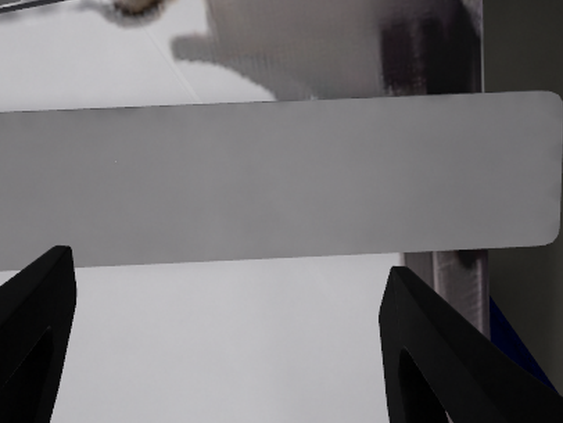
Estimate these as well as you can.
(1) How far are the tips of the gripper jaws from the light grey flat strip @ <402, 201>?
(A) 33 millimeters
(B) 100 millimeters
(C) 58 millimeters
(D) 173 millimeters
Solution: D
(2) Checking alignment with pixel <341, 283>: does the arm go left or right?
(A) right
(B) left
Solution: A
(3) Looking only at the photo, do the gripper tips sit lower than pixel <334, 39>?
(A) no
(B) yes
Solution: B
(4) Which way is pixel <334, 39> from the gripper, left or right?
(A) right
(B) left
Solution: A
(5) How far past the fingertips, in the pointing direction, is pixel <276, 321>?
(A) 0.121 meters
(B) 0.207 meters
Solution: A
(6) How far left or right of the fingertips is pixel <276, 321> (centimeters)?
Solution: right: 1.8 centimeters
